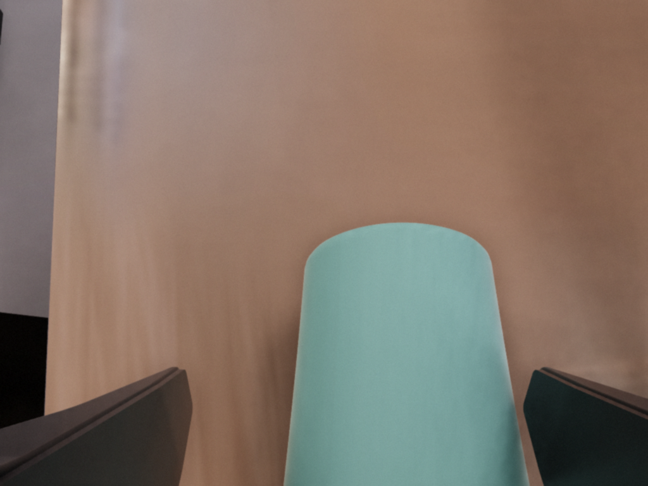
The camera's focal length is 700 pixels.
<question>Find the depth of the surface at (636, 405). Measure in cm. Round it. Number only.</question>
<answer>9</answer>
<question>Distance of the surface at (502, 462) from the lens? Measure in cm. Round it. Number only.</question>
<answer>12</answer>
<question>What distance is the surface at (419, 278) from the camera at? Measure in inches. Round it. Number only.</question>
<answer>5</answer>
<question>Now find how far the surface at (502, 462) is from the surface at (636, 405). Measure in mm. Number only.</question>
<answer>34</answer>
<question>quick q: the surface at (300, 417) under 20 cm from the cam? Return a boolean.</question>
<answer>True</answer>
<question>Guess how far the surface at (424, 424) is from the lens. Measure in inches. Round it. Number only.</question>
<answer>4</answer>
